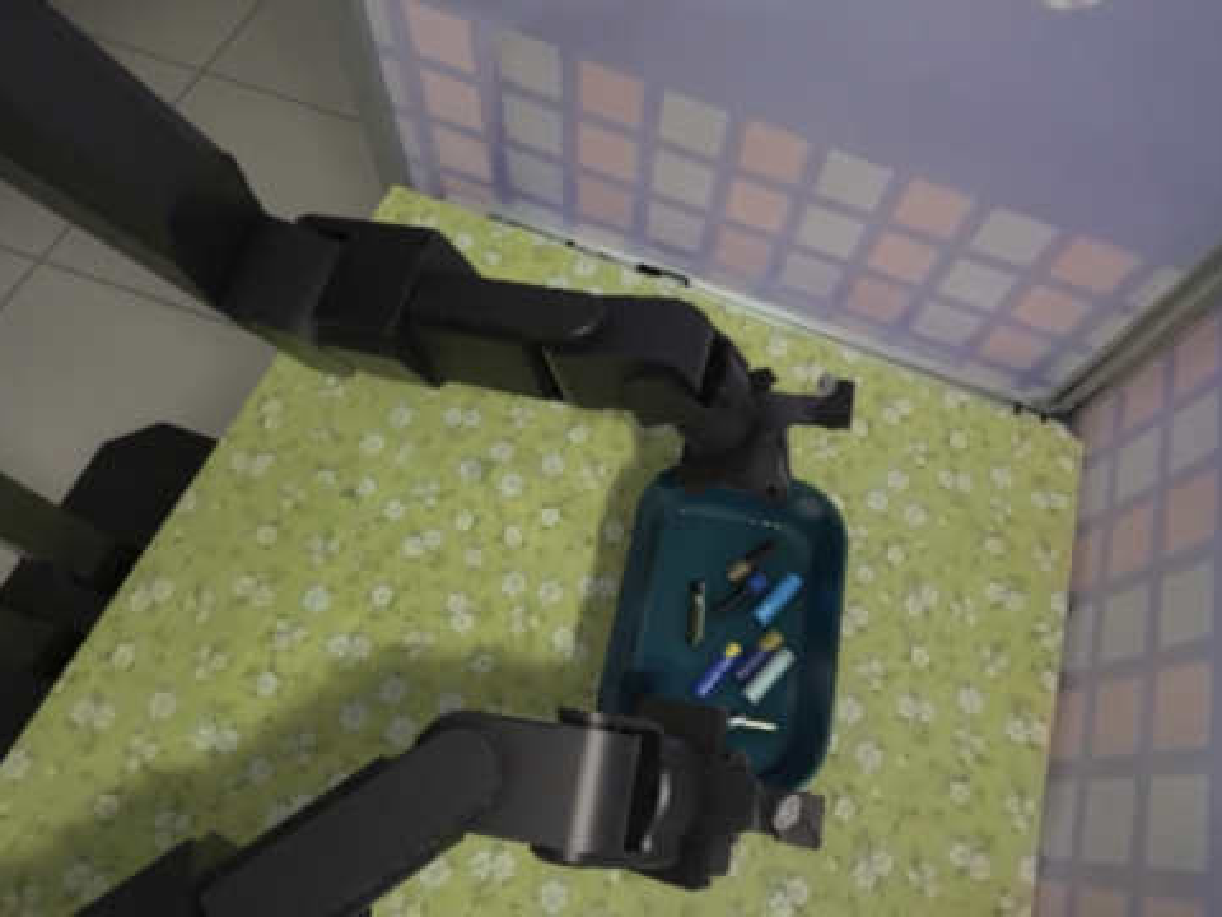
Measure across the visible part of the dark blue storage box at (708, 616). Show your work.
Actual span ≈ 16.7 cm
Endpoints: (618, 597), (839, 644)
Span in the image = sqrt((839 - 618)^2 + (644 - 597)^2) = 226 px
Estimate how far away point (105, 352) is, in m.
1.531
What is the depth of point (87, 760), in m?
0.588
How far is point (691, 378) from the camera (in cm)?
50.8
